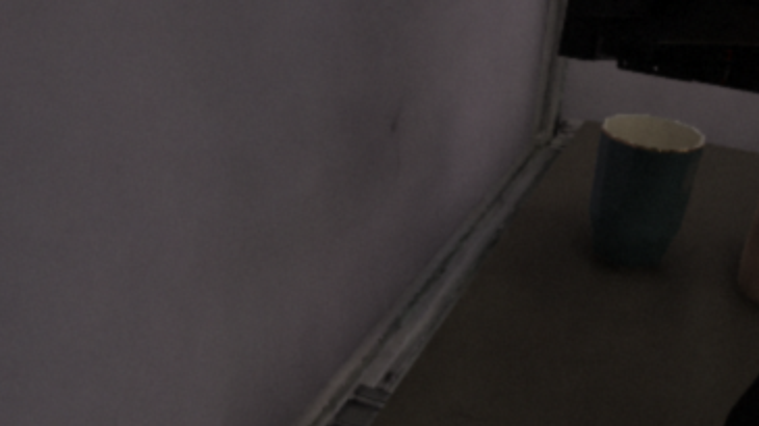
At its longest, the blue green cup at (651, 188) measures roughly 13.2 centimetres.
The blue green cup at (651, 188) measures 7.8 centimetres across.
